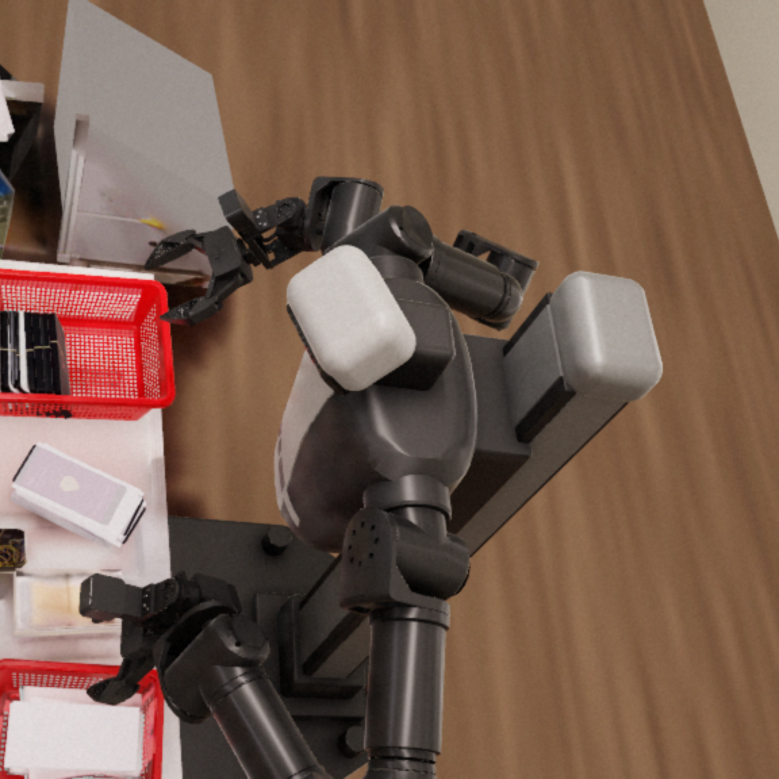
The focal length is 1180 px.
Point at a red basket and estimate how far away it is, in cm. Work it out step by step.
Pixel: (154, 294)
Edge pixels: (74, 418), (81, 274)
Size in the image = √((81 − 74)² + (418 − 274)²) = 144 px
Real size ≈ 24.2 cm
Depth = focal length × real size / size in the image = 1180 × 24.2 / 144 = 198.3 cm
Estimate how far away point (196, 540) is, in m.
2.409
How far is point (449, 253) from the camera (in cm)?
166.2
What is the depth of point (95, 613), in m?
1.405
